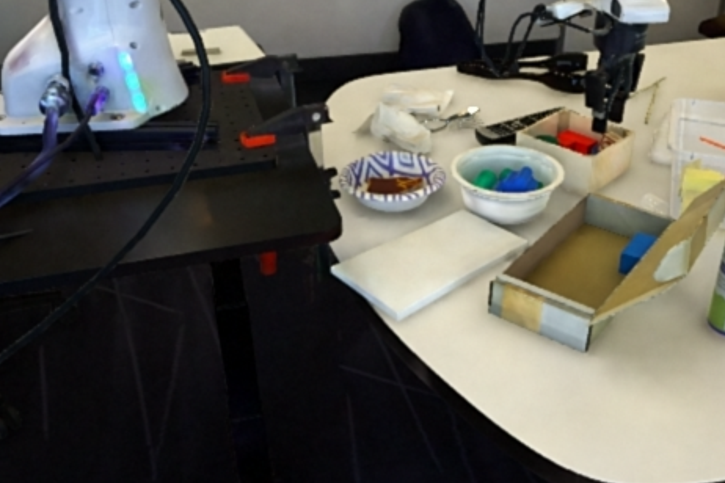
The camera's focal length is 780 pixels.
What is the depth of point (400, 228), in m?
1.047
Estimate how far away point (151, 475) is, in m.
1.617
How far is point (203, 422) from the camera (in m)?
1.750
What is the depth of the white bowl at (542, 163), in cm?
103.7
